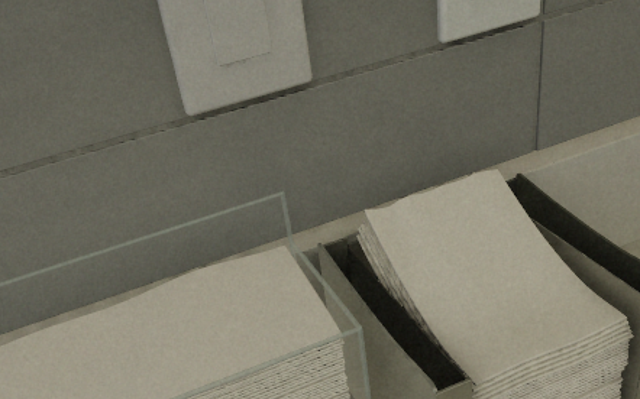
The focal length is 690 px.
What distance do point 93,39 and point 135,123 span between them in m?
0.05

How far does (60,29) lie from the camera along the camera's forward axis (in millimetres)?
353

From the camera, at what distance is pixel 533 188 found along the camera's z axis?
1.510 ft

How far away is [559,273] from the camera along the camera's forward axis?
15.94 inches

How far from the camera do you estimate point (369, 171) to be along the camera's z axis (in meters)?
0.47

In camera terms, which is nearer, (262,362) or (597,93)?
(262,362)

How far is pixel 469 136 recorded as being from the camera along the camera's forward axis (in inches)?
19.26

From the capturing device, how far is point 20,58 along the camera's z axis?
0.35 metres

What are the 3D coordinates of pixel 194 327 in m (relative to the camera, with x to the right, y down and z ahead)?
(-0.066, 0.068, 0.361)

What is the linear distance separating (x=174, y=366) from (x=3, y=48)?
180 millimetres

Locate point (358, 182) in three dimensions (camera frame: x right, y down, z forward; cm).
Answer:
(2.5, -1.1, 46.7)

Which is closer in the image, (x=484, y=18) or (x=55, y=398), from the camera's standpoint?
(x=55, y=398)

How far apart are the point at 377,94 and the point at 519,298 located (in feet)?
0.50

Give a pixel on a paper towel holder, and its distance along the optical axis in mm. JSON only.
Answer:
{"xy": [222, 373], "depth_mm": 338}

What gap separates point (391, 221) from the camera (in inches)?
16.54

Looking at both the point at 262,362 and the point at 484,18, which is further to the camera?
the point at 484,18

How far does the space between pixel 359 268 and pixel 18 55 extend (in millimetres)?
224

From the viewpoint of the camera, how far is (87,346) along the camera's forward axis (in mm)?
360
